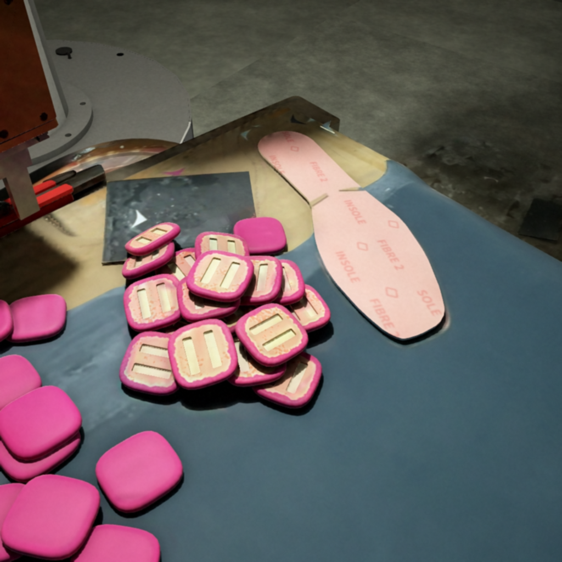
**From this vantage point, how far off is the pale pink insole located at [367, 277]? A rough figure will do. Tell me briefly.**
41 centimetres or so.

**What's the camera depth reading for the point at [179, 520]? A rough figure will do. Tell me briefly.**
Roughly 29 centimetres.

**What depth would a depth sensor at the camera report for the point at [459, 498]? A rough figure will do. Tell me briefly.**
Looks like 31 centimetres.

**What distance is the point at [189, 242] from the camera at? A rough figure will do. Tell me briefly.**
44 centimetres or so.

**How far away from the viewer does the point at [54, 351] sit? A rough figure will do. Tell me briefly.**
I'd estimate 36 centimetres.

